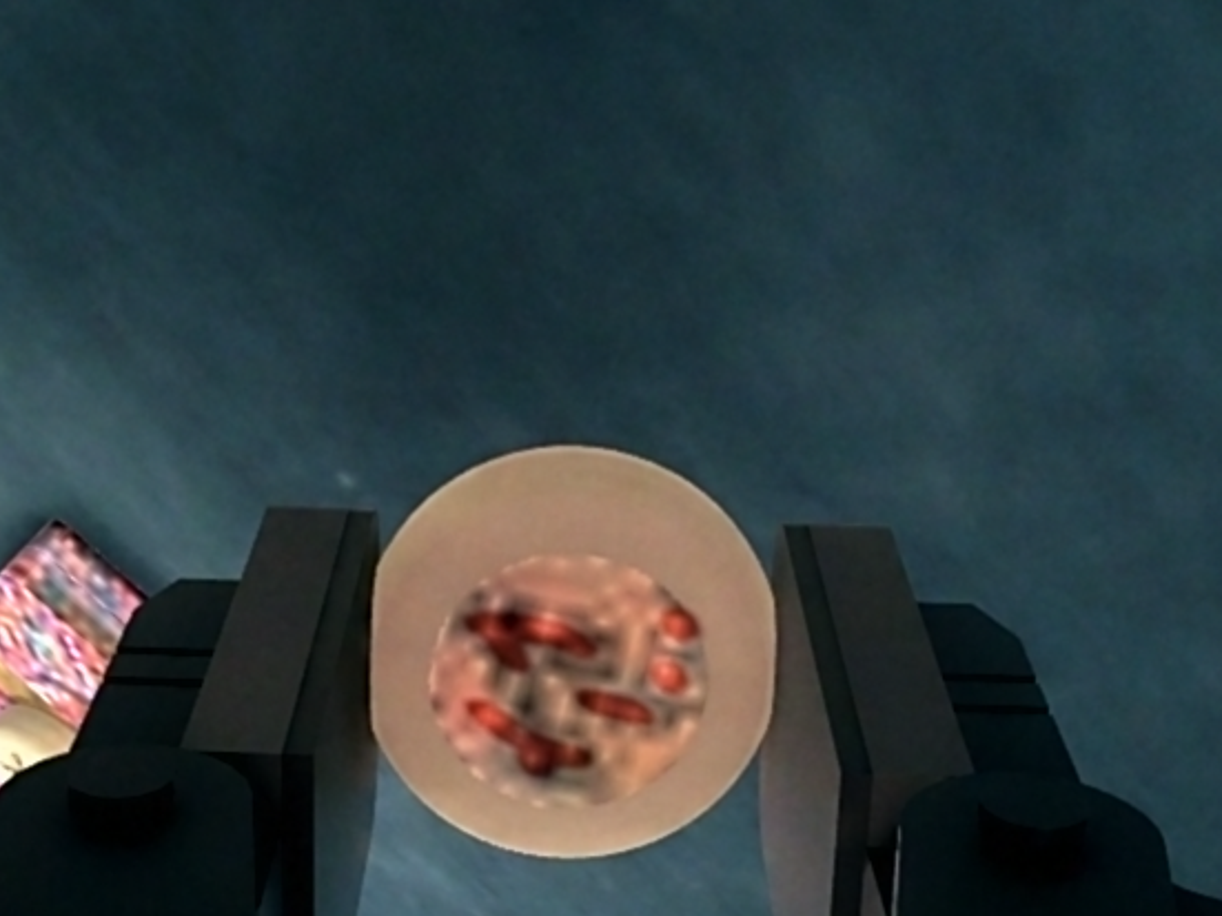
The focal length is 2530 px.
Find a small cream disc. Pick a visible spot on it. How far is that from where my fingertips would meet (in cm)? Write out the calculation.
Where the fingertips would meet: at (570, 702), depth ≈ 15.5 cm
Small cream disc: at (617, 593), depth ≈ 15.3 cm
Forward = object depth - fingertip depth = 15.3 - 15.5 = -0.2 cm
Right of the fingertips ≈ 0.3 cm
Down from the fingertips ≈ -0.7 cm
Distance = √(forward² + right² + down²) = √((-0.2)² + 0.3² + (-0.7)²) = 0.8 cm
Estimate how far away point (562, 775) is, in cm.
15.8
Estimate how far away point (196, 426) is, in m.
0.417
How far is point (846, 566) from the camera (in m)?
0.148
